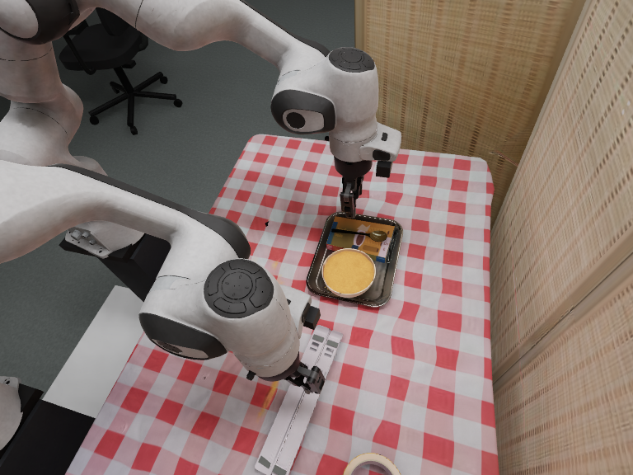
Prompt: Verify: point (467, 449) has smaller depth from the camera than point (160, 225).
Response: No.

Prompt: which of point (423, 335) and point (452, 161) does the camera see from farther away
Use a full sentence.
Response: Out of point (423, 335) and point (452, 161), the one further from the camera is point (452, 161).

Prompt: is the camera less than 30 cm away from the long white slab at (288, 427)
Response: No.

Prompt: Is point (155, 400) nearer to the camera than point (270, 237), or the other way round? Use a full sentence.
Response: Of point (270, 237) and point (155, 400), the one in front from the camera's view is point (155, 400).

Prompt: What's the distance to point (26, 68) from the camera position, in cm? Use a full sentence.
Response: From the viewpoint of this photo, point (26, 68) is 61.2 cm away.

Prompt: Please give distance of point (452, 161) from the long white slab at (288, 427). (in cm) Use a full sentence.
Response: Measured point to point, point (452, 161) and the long white slab at (288, 427) are 82.3 cm apart.

